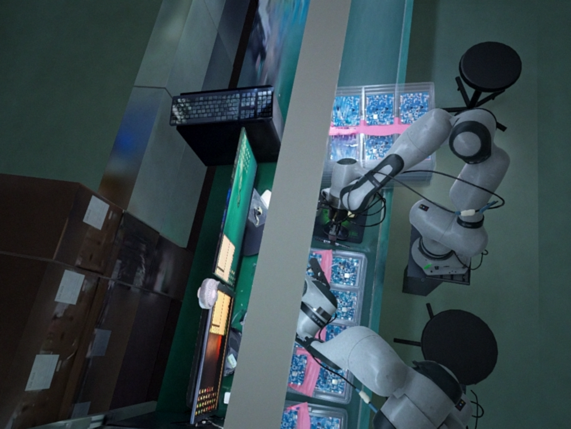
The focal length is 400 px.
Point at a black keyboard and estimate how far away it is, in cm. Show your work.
Position in the image: (189, 110)
Opposite edges: (170, 110), (273, 102)
Size in pixels = √((273 - 170)² + (110 - 102)²) = 103 px
True size ≈ 42.8 cm
Depth = focal length × true size / size in pixels = 400 × 42.8 / 103 = 166.2 cm
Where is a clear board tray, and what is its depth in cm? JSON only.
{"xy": [363, 268], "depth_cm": 159.8}
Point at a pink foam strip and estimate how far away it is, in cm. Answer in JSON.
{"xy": [388, 129], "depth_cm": 161.4}
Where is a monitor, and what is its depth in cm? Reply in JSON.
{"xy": [202, 391], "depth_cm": 132.0}
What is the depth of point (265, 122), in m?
1.588
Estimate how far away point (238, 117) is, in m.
1.598
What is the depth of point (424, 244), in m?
1.453
